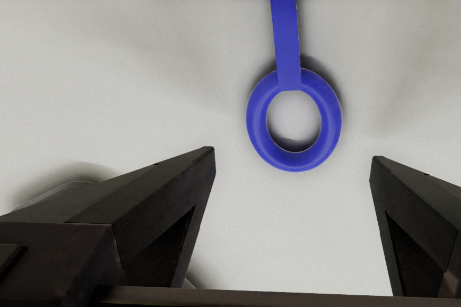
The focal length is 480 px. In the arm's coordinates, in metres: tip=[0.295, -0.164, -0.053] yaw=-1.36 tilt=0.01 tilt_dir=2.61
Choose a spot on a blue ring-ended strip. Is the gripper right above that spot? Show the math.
Blue ring-ended strip: pixel (281, 10)
Going straight down, the gripper lands at: (289, 122)
Offset right in the picture ≈ -0.004 m
Offset up in the picture ≈ 0.046 m
Picture right, in the arm's axes = (cos(yaw), sin(yaw)) = (cos(-1.36), sin(-1.36)) = (0.209, -0.978)
Picture up, in the arm's axes = (-sin(yaw), cos(yaw)) = (0.978, 0.209)
Move = offset right * picture right + offset up * picture up = -0.004 * (0.209, -0.978) + 0.046 * (0.978, 0.209) = (0.044, 0.014) m
New position = tip + move = (0.295, -0.164) + (0.044, 0.014) = (0.339, -0.150) m
Length of the move = sqrt(0.044^2 + 0.014^2) = 0.046 m
Lined up (within 0.02 m)? 0.046 >= 0.02, so no
